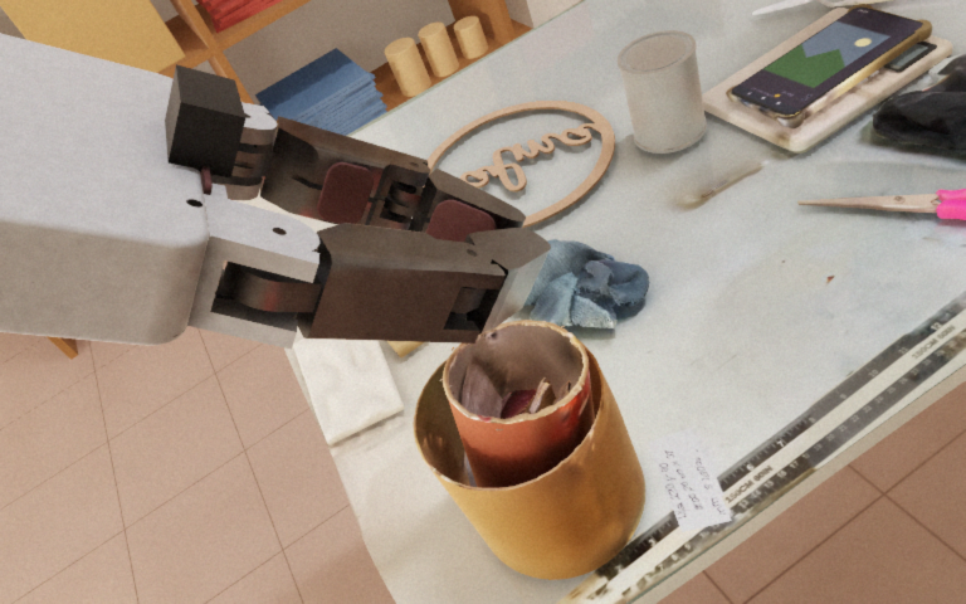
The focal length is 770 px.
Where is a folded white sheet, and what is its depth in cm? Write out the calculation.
Position in the image: (344, 403)
Edges: (309, 394), (387, 364)
Apparent span = √((387 − 309)² + (394 − 364)²) = 84 px
Physical span ≈ 6.7 cm
Distance = focal length × physical span ÷ apparent span = 770 × 6.7 ÷ 84 = 61.4 cm
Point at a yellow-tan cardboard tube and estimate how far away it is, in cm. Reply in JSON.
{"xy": [601, 473], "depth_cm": 40.3}
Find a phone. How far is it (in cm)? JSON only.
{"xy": [864, 38], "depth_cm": 67.0}
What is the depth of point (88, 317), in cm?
23.3
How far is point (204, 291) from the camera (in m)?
0.25
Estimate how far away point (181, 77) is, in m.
0.28
